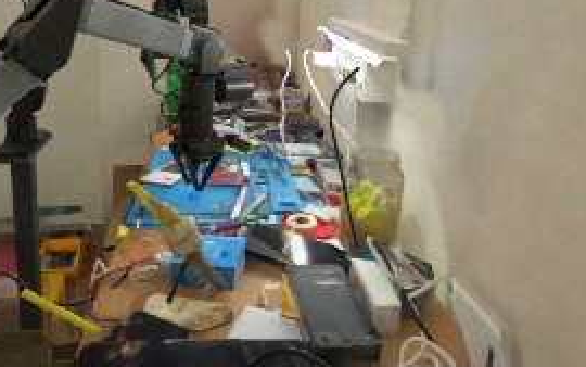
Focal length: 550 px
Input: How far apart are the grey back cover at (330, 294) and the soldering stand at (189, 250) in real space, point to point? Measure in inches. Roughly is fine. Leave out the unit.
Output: 8
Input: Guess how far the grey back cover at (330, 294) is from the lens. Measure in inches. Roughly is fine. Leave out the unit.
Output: 29
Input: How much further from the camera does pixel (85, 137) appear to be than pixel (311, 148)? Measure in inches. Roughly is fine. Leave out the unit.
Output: 47
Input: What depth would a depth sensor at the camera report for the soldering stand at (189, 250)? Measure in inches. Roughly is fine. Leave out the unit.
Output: 29
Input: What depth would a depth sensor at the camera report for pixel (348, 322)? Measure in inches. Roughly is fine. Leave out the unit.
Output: 27
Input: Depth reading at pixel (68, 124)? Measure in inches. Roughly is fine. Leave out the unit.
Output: 99
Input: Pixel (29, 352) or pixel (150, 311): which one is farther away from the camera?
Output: pixel (29, 352)
